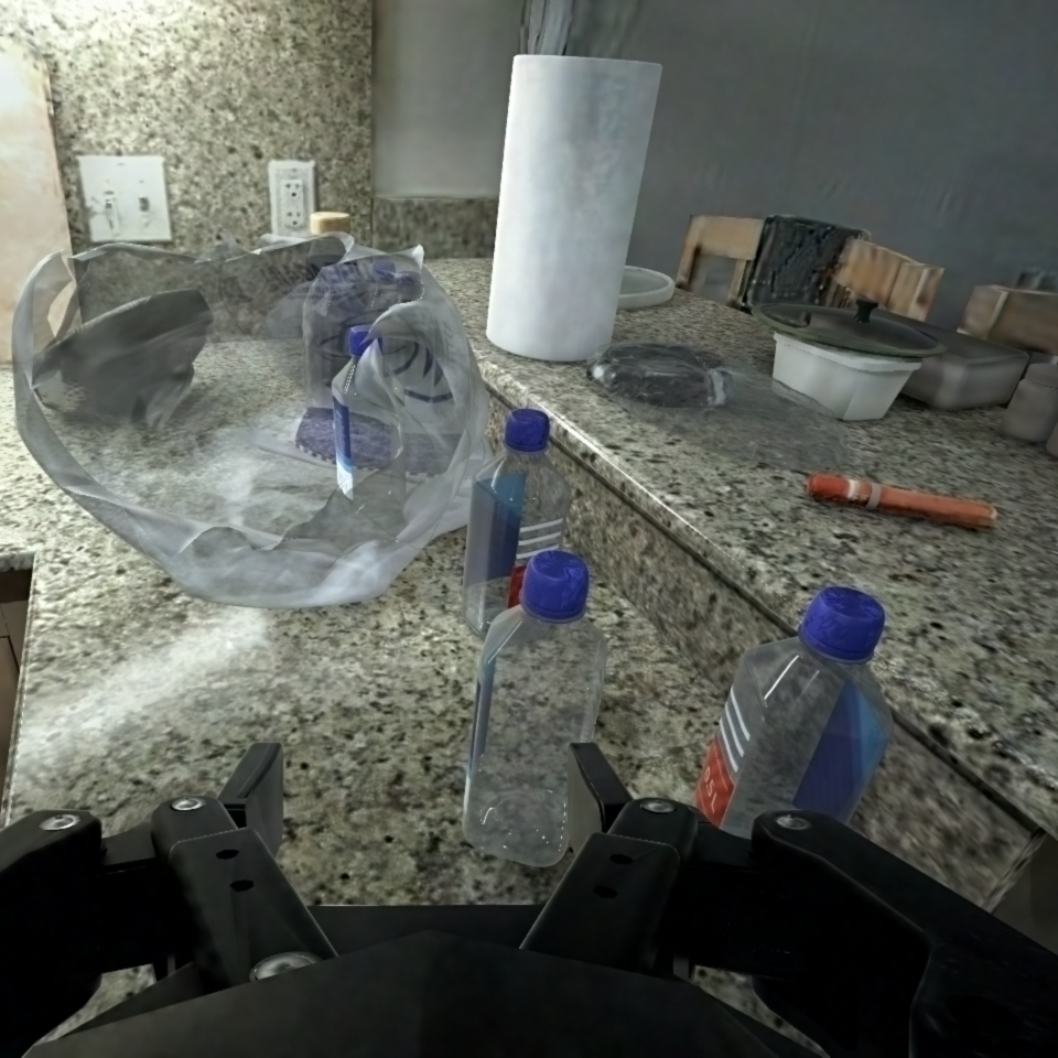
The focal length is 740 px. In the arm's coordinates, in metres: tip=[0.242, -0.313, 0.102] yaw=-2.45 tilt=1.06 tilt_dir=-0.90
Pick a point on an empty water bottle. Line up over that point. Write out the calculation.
Empty water bottle: pixel (514, 716)
Spot straight below the gripper: (409, 984)
Error right in the picture ≈ 0.050 m
Error up in the picture ≈ 0.147 m
Picture right, in the arm's axes = (cos(yaw), sin(yaw)) = (cos(-2.45), sin(-2.45)) = (-0.770, -0.638)
Picture up, in the arm's axes = (-sin(yaw), cos(yaw)) = (0.638, -0.770)
Move = error right × picture right + error up × picture up = 0.050 × (-0.770, -0.638) + 0.147 × (0.638, -0.770) = (0.055, -0.145) m
Target = tip + move = (0.242, -0.313) + (0.055, -0.145) = (0.297, -0.458) m
Distance to move = √(0.055² + (-0.145)²) = 0.155 m
Lined up to begin with (within 0.02 m)? 0.155 ≥ 0.02, so no
